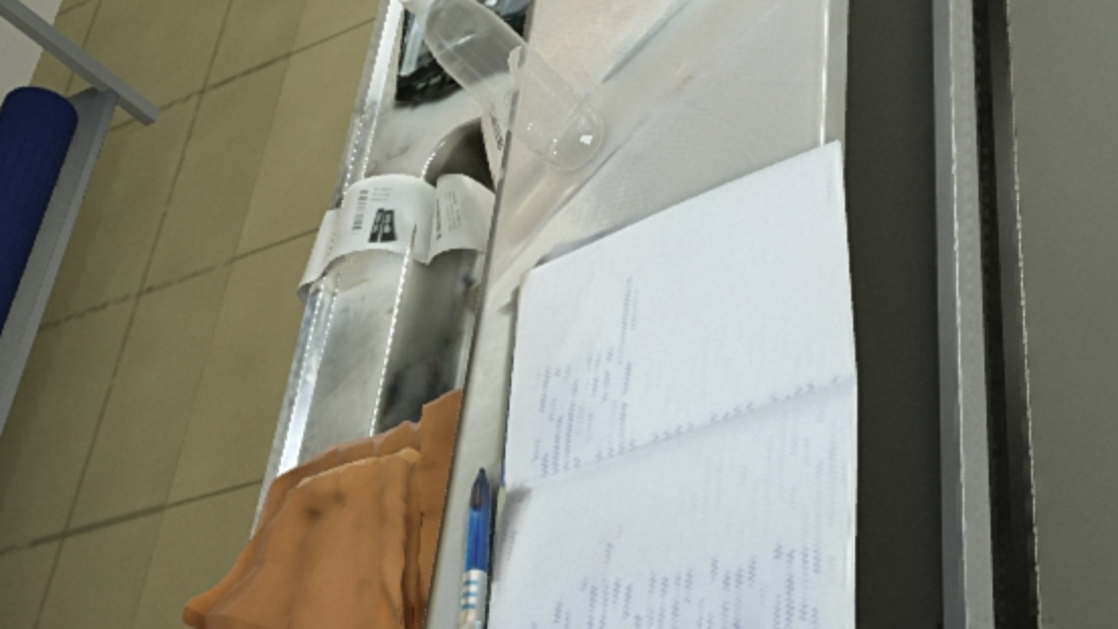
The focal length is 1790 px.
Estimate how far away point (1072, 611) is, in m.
1.472
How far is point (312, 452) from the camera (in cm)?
183.1
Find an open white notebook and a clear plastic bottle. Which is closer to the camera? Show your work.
Open white notebook: at (751, 391), depth: about 121.5 cm
Clear plastic bottle: at (463, 31), depth: about 135.9 cm
Depths: 121.5 < 135.9
Closer: open white notebook
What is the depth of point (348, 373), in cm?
187.1
